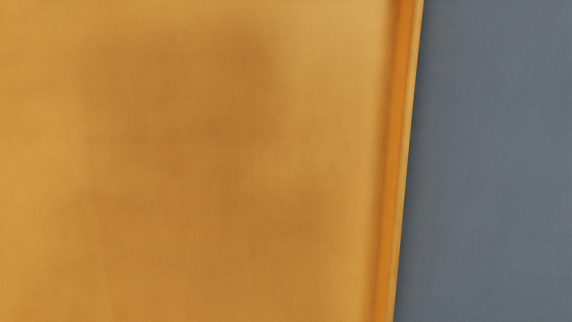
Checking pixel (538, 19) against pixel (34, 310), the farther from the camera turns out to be pixel (34, 310).
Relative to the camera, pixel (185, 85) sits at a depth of 7.7 inches.
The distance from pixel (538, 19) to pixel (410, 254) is 4.2 inches.
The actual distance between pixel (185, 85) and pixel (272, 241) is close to 3.0 inches.
